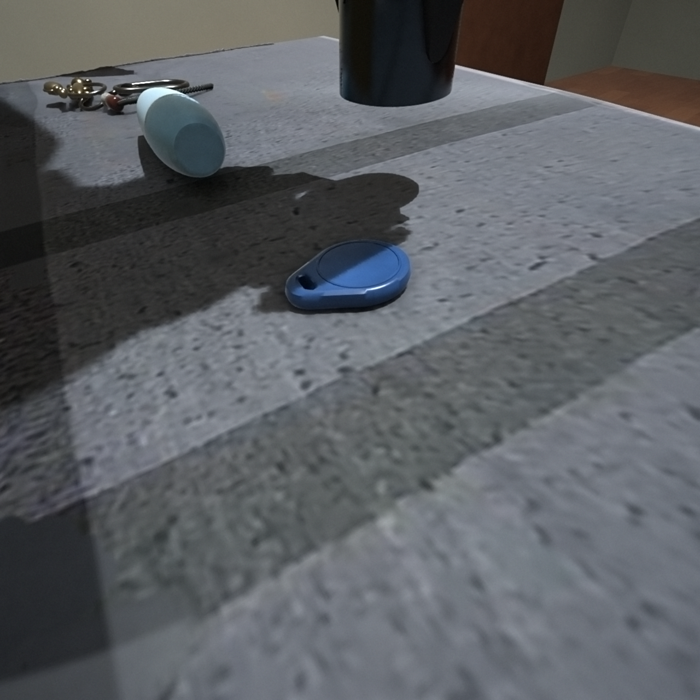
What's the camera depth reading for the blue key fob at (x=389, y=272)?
approx. 10.3 cm
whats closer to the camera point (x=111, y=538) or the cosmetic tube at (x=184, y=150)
point (x=111, y=538)
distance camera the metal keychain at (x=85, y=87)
approx. 25.2 cm
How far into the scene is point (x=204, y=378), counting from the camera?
approx. 8.8 cm
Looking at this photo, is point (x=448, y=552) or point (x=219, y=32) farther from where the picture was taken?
point (x=219, y=32)
